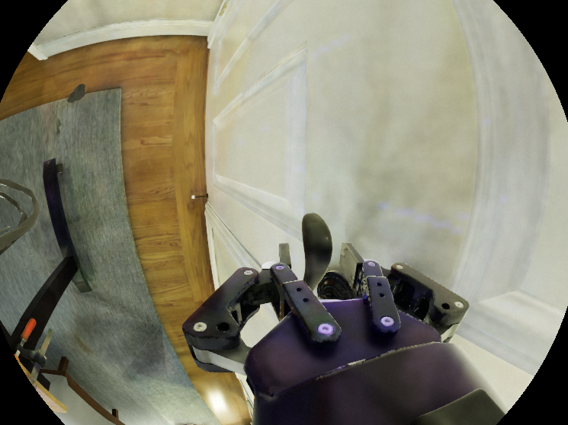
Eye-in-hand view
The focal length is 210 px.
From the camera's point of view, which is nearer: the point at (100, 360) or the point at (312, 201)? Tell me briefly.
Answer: The point at (312, 201), by the look of it.
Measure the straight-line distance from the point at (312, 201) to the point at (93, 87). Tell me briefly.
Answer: ~113.0 centimeters
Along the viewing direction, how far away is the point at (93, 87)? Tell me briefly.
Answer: The depth is 54.8 centimeters.
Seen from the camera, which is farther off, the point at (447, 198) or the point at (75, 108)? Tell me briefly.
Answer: The point at (75, 108) is the more distant one.
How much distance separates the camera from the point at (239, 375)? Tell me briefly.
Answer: Maybe 120.0 centimeters.
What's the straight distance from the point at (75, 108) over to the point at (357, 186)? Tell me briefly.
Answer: They're about 118.5 centimeters apart.
